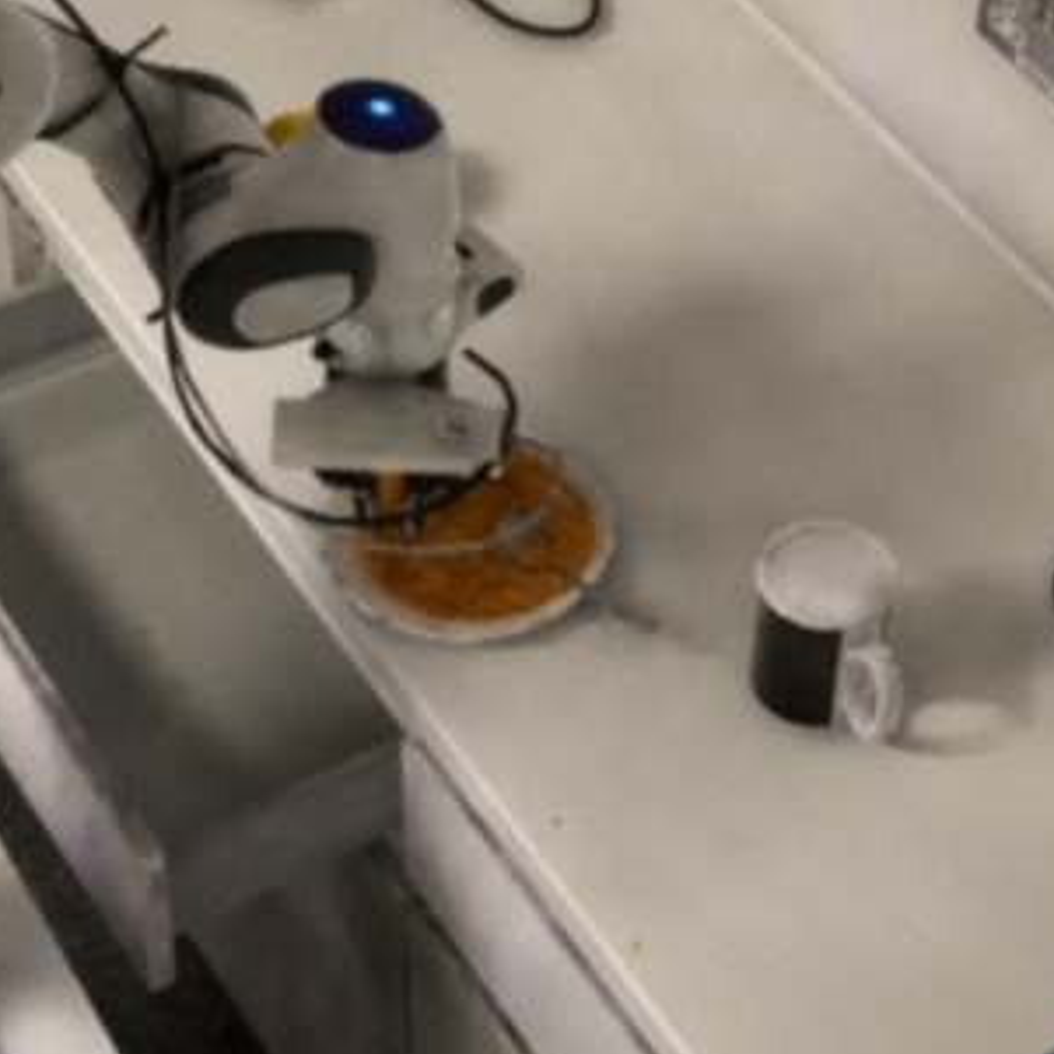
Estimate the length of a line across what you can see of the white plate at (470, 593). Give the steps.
True size: about 15.4 cm
Opposite edges: (336, 583), (580, 598)
Size in pixels = sqrt((580 - 336)^2 + (598 - 583)^2) = 244 px
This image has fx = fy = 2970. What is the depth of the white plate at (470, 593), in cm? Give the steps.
Depth = focal length * true size / size in pixels = 2970 * 15.4 / 244 = 187.5 cm
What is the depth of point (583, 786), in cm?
180.5
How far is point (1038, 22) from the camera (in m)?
2.060
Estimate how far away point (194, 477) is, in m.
2.223
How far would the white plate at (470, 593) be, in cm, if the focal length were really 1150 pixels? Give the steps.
Depth = focal length * true size / size in pixels = 1150 * 15.4 / 244 = 72.6 cm
